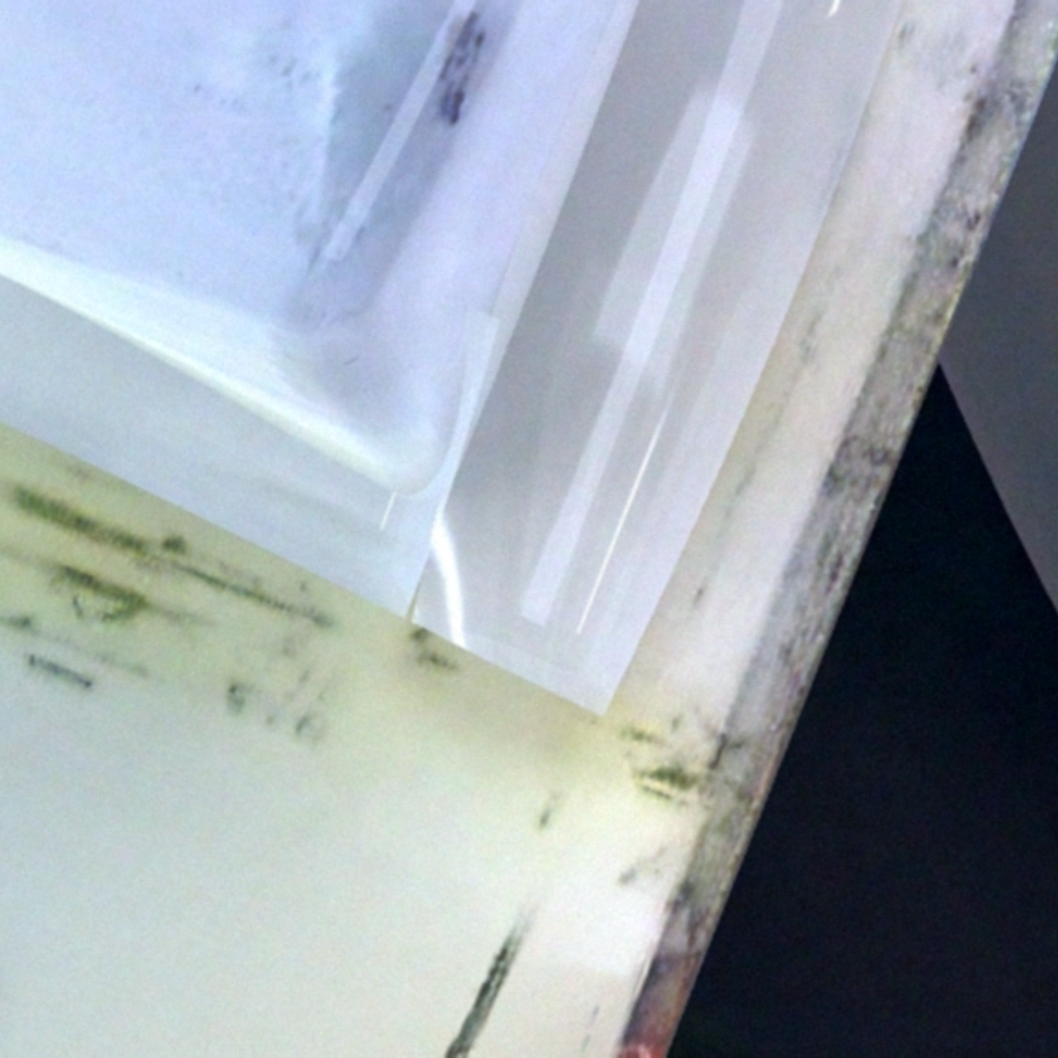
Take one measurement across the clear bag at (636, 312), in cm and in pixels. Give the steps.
Physical size: about 6.8 cm
Opposite edges: (510, 262), (765, 364)
Size in pixels = sqrt((765 - 510)^2 + (364 - 262)^2) = 275 px
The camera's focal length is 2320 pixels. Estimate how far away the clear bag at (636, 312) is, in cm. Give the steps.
Distance from the camera = focal length * physical size / size in pixels = 2320 * 6.8 / 275 = 57.4 cm
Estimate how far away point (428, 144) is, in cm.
47.0
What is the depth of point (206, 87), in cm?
47.5
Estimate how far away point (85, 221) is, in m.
0.470
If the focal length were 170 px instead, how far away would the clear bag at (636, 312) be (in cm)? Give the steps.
Distance from the camera = focal length * physical size / size in pixels = 170 * 6.8 / 275 = 4.2 cm
